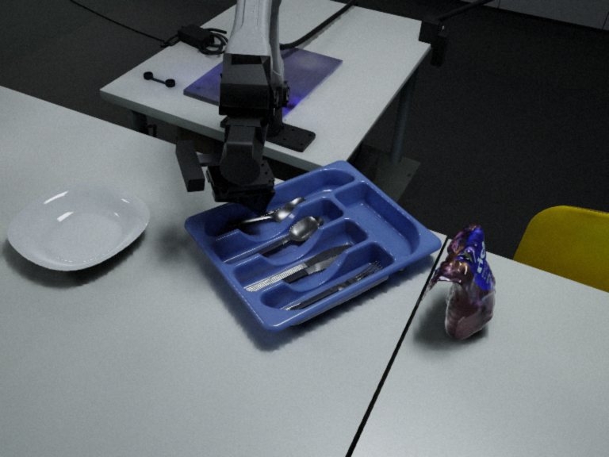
Measured in 3D, the distance from the bag near column 470, row 250 to the white plate near column 93, row 207 is 0.66 m.
Measured in 3D, the distance from the spot at column 529, row 167 to the steel teaspoon near column 285, row 211 is 1.76 m.
Measured in 3D, the distance from the spot at column 492, row 351 to the cutlery near column 305, row 224 is 0.37 m.
